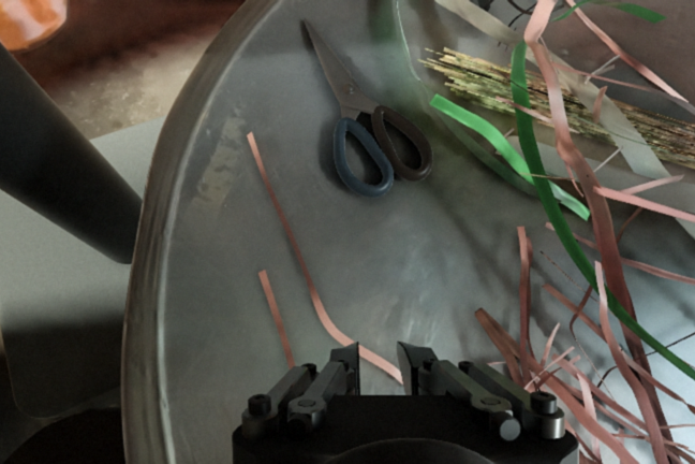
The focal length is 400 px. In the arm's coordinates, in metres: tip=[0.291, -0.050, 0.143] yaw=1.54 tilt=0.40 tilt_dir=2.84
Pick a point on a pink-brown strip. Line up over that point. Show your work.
Pink-brown strip: at (642, 403)
Going straight down, the gripper lands at: (361, 356)
Offset right in the image: about 0.184 m
Offset up in the image: about -0.033 m
Image right, in the arm's axes = (cos(yaw), sin(yaw)) = (cos(1.54), sin(1.54)) = (0.031, 1.000)
Image up, in the arm's axes = (-sin(yaw), cos(yaw)) = (-1.000, 0.031)
Move = offset right * image right + offset up * image up = 0.184 * (0.031, 1.000) + (-0.033) * (-1.000, 0.031) = (0.039, 0.183) m
Goal = tip + move = (0.291, -0.050) + (0.039, 0.183) = (0.330, 0.133) m
Length of the move = sqrt(0.039^2 + 0.183^2) = 0.187 m
Lined up to begin with (within 0.02 m)? 0.187 >= 0.02, so no
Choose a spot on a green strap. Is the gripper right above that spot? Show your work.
Green strap: at (478, 121)
Going straight down, the gripper lands at: (361, 356)
Offset right in the image: about 0.103 m
Offset up in the image: about 0.187 m
Image right, in the arm's axes = (cos(yaw), sin(yaw)) = (cos(1.54), sin(1.54)) = (0.031, 1.000)
Image up, in the arm's axes = (-sin(yaw), cos(yaw)) = (-1.000, 0.031)
Move = offset right * image right + offset up * image up = 0.103 * (0.031, 1.000) + 0.187 * (-1.000, 0.031) = (-0.184, 0.109) m
Goal = tip + move = (0.291, -0.050) + (-0.184, 0.109) = (0.107, 0.059) m
Length of the move = sqrt((-0.184)^2 + 0.109^2) = 0.214 m
Lined up (within 0.02 m)? 0.214 >= 0.02, so no
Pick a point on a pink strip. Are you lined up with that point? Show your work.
Pink strip: at (265, 281)
Going straight down, the gripper lands at: (361, 356)
Offset right in the image: about -0.073 m
Offset up in the image: about 0.056 m
Image right, in the arm's axes = (cos(yaw), sin(yaw)) = (cos(1.54), sin(1.54)) = (0.031, 1.000)
Image up, in the arm's axes = (-sin(yaw), cos(yaw)) = (-1.000, 0.031)
Move = offset right * image right + offset up * image up = -0.073 * (0.031, 1.000) + 0.056 * (-1.000, 0.031) = (-0.058, -0.071) m
Goal = tip + move = (0.291, -0.050) + (-0.058, -0.071) = (0.233, -0.121) m
Length of the move = sqrt((-0.058)^2 + (-0.071)^2) = 0.092 m
Lined up (within 0.02 m)? 0.092 >= 0.02, so no
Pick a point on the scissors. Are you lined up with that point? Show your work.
Scissors: at (351, 101)
Going straight down, the gripper lands at: (361, 356)
Offset right in the image: about -0.003 m
Offset up in the image: about 0.221 m
Image right, in the arm's axes = (cos(yaw), sin(yaw)) = (cos(1.54), sin(1.54)) = (0.031, 1.000)
Image up, in the arm's axes = (-sin(yaw), cos(yaw)) = (-1.000, 0.031)
Move = offset right * image right + offset up * image up = -0.003 * (0.031, 1.000) + 0.221 * (-1.000, 0.031) = (-0.221, 0.004) m
Goal = tip + move = (0.291, -0.050) + (-0.221, 0.004) = (0.070, -0.046) m
Length of the move = sqrt((-0.221)^2 + 0.004^2) = 0.221 m
Lined up (within 0.02 m)? 0.221 >= 0.02, so no
